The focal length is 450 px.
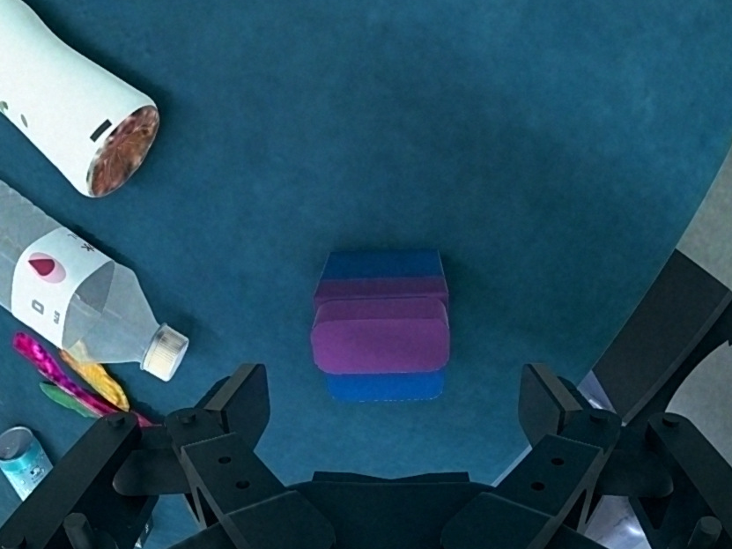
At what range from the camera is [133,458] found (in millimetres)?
92

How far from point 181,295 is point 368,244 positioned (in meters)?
0.13

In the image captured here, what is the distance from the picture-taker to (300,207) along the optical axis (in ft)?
0.83

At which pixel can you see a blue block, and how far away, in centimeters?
(345, 261), 24.9 centimeters

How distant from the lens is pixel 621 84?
20.9cm

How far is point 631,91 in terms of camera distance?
21.0 centimetres

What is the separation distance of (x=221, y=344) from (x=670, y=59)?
0.35 meters

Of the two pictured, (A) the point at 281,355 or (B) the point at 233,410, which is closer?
(B) the point at 233,410

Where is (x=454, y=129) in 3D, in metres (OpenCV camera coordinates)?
(0.048, -0.079, 0.230)

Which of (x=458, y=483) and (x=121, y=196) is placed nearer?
(x=458, y=483)

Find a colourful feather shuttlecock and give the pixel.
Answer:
(35, 353)

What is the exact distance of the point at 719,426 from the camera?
0.743ft

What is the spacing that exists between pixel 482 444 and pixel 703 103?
0.29m

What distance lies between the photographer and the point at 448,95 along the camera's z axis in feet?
0.73

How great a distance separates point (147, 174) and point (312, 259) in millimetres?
118

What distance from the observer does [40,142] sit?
0.607ft

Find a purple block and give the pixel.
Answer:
(408, 349)

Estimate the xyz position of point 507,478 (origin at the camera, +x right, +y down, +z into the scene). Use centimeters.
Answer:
(2.4, 3.5, 6.8)

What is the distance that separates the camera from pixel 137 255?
27.4 cm
